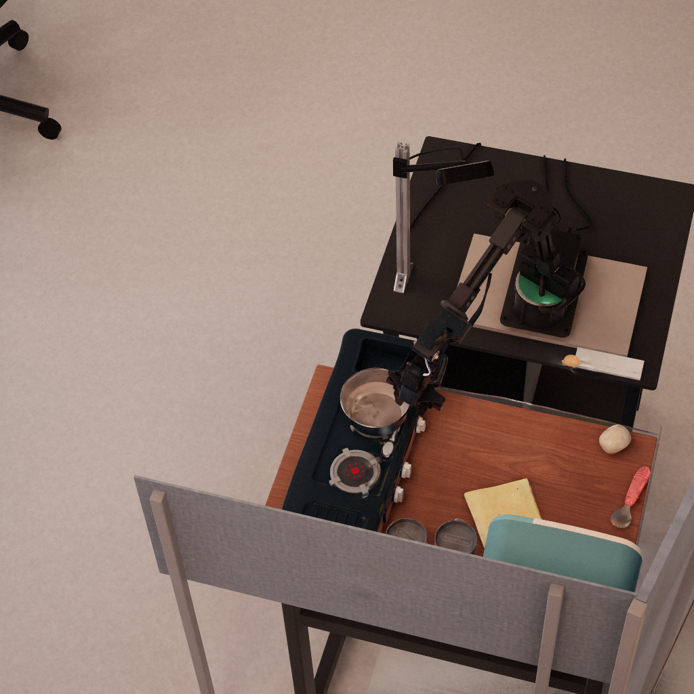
Q: the depth at the point at (118, 609)?
[1] 1.6 m
[2] 3.2 m
A: 2
Q: What depth does the camera see the red handled utensil at (621, 521) at?
[1] 1.6 m
[2] 2.5 m
A: 2
Q: Estimate the depth separation of the point at (495, 70) relative to the point at (517, 486).
[1] 14.3 m
[2] 1.6 m
[3] 6.9 m
[4] 3.3 m
A: 2
Q: What's the range from the camera to the point at (207, 340)?
[1] 3.7 m
[2] 1.7 m
A: 1
Q: What's the camera's distance to the point at (646, 196)?
[1] 2.9 m
[2] 6.4 m
A: 1
